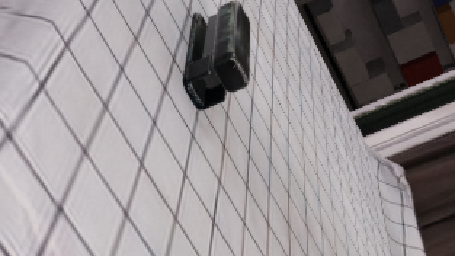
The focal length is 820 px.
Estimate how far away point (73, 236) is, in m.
0.341
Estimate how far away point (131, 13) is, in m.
0.521
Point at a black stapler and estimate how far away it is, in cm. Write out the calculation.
Position in the image: (217, 53)
Edges: (186, 55), (250, 55)
Size in pixels = 250 - 186 = 64 px
Real size ≈ 4.6 cm
Distance from the camera = focal length × real size / size in pixels = 820 × 4.6 / 64 = 58.9 cm
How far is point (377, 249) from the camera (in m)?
1.061
